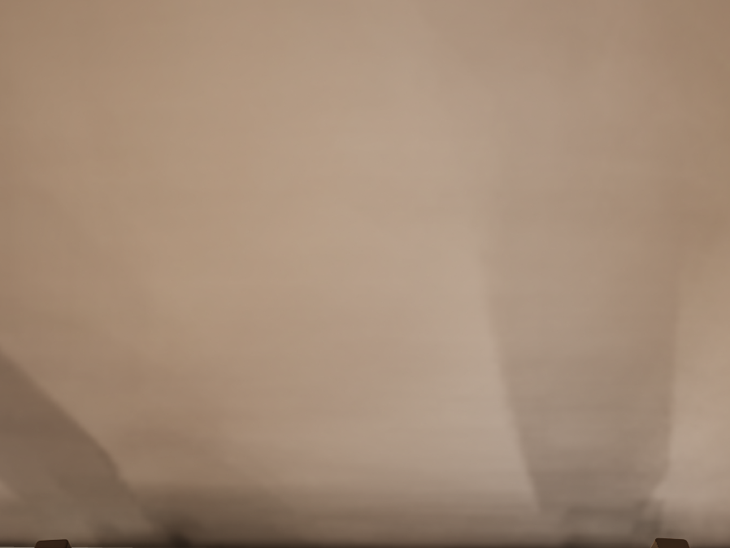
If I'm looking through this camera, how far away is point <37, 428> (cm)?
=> 10.0 cm
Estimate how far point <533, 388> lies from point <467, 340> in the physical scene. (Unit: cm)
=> 1.4 cm
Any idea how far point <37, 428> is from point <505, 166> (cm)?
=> 7.5 cm
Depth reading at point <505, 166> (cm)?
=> 6.8 cm
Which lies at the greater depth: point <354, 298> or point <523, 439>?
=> Point <523, 439>
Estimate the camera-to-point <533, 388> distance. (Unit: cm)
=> 9.3 cm
